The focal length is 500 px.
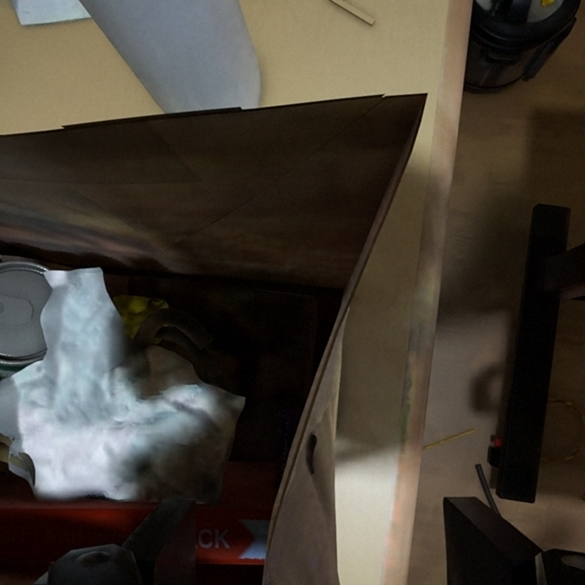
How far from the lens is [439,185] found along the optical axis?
0.484 m

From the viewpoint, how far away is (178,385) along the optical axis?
0.252 m

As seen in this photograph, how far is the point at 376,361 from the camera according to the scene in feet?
1.536

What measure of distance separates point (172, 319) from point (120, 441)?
68mm

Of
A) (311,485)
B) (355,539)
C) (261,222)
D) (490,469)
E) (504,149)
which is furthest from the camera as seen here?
(504,149)

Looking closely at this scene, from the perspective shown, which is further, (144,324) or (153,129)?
(144,324)

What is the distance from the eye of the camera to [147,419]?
0.857 ft

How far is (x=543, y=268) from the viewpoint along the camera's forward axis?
3.675 ft

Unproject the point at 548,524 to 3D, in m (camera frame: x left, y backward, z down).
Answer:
(-0.583, -1.140, 0.527)

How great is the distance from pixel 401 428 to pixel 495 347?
2.716ft

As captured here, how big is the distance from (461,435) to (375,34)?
0.945m

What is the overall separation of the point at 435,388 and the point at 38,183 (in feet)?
3.760

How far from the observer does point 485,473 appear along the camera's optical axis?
116.4 cm

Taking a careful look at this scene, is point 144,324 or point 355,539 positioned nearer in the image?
point 144,324

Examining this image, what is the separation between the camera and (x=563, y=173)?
1.226m

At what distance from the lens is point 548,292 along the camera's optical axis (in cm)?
108.3

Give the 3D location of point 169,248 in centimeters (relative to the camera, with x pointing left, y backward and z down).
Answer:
(8.3, -33.8, -3.0)
